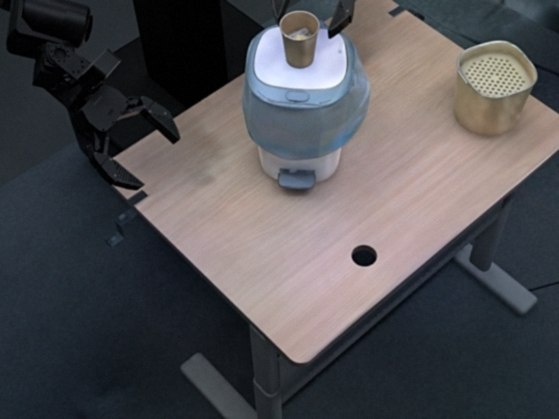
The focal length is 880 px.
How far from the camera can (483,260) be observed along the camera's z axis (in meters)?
2.30

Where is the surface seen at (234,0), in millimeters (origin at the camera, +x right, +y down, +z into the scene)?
(-154, -726, 3039)

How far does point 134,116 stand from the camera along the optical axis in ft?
7.59

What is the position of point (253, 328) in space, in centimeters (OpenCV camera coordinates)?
(-4.6, 21.5, 158.6)

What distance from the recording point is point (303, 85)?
1.54 m

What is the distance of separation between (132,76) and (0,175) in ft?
1.77

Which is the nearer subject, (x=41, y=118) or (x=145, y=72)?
(x=145, y=72)

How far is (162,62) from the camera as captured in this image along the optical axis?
7.443 ft

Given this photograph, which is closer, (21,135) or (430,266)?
(430,266)

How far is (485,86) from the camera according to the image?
5.691ft

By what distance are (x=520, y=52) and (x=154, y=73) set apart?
1015 millimetres

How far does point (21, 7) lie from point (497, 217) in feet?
4.06

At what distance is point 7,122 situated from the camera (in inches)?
107.47

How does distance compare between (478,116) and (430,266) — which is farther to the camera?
(430,266)

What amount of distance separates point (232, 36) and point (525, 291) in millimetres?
1072

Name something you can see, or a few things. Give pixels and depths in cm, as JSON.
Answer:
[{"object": "brown paper cup", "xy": [301, 59], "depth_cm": 153.4}, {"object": "beige strainer bucket", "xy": [494, 119], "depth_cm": 174.4}, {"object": "bin", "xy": [286, 131], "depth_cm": 157.2}, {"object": "perforated beige container", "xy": [498, 48], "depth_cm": 178.1}]

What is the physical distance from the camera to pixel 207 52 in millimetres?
2239

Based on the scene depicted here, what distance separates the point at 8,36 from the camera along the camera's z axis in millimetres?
1424
